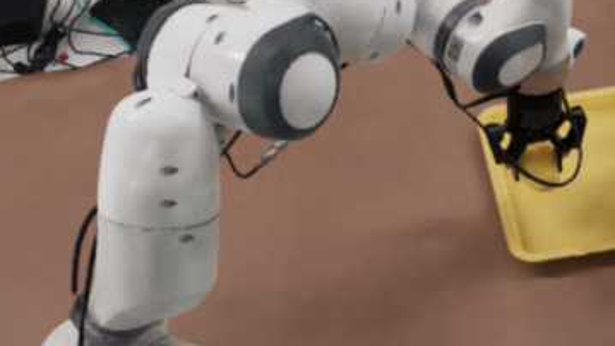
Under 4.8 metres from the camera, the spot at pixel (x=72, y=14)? Yes
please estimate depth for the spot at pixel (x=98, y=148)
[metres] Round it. 1.9 metres from the camera.
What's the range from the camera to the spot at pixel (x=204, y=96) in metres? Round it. The depth is 1.0 metres.
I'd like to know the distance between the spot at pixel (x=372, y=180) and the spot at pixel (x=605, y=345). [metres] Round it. Just about 0.5 metres.
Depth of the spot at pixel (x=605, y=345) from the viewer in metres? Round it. It's roughly 1.4 metres from the lens.
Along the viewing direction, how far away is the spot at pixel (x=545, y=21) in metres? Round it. Approximately 1.3 metres.
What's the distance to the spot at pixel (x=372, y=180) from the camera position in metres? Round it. Roughly 1.7 metres from the viewpoint.
